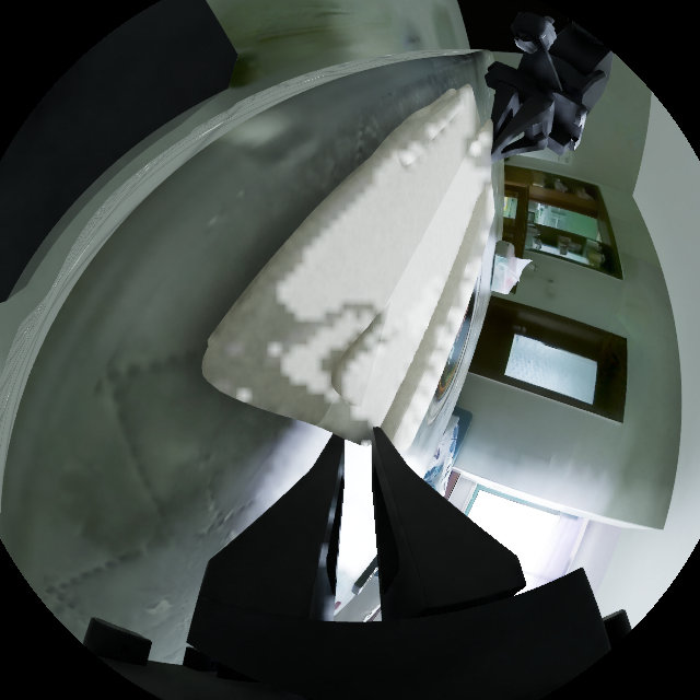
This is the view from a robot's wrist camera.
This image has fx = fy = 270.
Has the cream folded cloth at pixel column 293, row 351 got more than 30 millimeters of space between it and the camera?
[A] Yes [B] No
Answer: A
Work out which of the spot at column 457, row 183 and the spot at column 403, row 245 is closer to the camera.
[A] the spot at column 403, row 245 [B] the spot at column 457, row 183
Answer: A
Tell me which of the spot at column 427, row 294 and the spot at column 382, row 438 is more distant from the lens.
[A] the spot at column 382, row 438 [B] the spot at column 427, row 294
Answer: B
How much farther away does the spot at column 551, row 136 sit than the spot at column 339, row 457?
[A] 76 millimeters [B] 29 millimeters [C] 18 millimeters [D] 47 millimeters
Answer: A
What's the depth of the spot at column 515, row 96 in this frame?
[A] 88 millimeters [B] 133 millimeters
Answer: B
